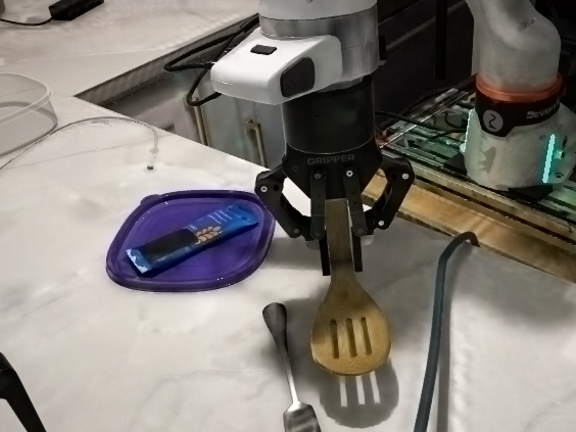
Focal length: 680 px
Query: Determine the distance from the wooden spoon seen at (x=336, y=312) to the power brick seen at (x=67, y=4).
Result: 1105 mm
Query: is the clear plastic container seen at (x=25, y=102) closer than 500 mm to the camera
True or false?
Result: False
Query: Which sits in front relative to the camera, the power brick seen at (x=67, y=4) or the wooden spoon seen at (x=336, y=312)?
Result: The wooden spoon
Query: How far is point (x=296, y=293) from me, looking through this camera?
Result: 648 mm
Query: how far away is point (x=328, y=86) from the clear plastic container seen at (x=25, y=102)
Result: 728 mm
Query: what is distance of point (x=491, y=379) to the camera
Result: 533 mm
